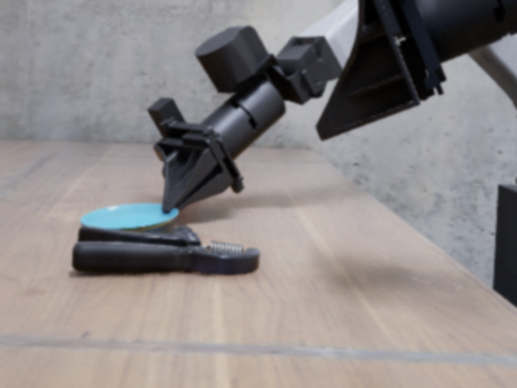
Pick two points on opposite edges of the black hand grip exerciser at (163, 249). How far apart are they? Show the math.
Real size ≈ 15.9 cm
Endpoints: (72, 248), (260, 251)
Apparent size = √((260 - 72)² + (251 - 248)²) = 188 px
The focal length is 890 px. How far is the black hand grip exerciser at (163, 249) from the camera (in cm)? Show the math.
Distance from the camera = focal length × real size / apparent size = 890 × 15.9 / 188 = 75.3 cm
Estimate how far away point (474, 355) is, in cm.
54.0
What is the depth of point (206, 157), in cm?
94.0
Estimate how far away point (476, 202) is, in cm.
178.9
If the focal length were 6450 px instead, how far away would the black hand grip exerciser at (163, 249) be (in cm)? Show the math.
Distance from the camera = focal length × real size / apparent size = 6450 × 15.9 / 188 = 545.5 cm
